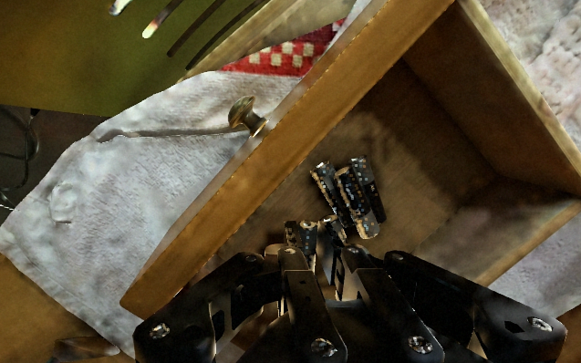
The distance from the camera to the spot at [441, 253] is 18.9cm.
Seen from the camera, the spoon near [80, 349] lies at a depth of 21.8cm.
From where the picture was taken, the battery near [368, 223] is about 17.6cm away.
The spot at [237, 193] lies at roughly 11.6cm from the camera.
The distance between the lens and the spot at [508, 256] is 15.7cm.
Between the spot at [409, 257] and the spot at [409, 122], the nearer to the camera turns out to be the spot at [409, 257].
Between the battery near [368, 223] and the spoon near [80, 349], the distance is 26.1cm.
